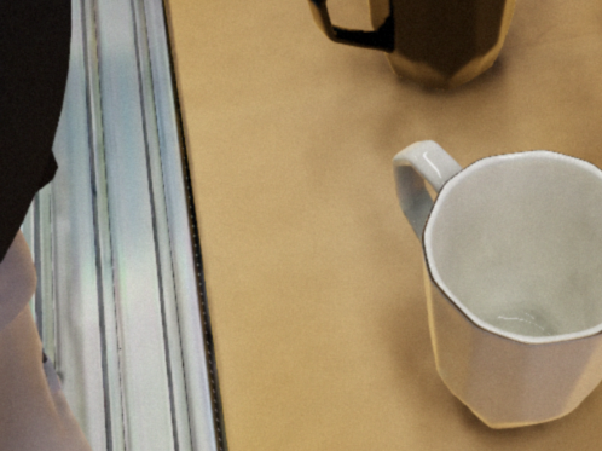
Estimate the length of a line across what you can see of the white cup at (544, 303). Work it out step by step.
Actual span ≈ 10.8 cm
Opposite edges: (509, 153), (570, 410)
Apparent span = √((570 − 509)² + (410 − 153)²) = 264 px
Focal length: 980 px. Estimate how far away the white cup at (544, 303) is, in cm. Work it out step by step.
Distance from the camera = focal length × actual span / apparent span = 980 × 10.8 / 264 = 40.1 cm
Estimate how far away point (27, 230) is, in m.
0.51
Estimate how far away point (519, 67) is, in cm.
55.8
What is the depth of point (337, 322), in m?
0.47
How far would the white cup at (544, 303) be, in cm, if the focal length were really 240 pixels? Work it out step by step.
Distance from the camera = focal length × actual span / apparent span = 240 × 10.8 / 264 = 9.8 cm
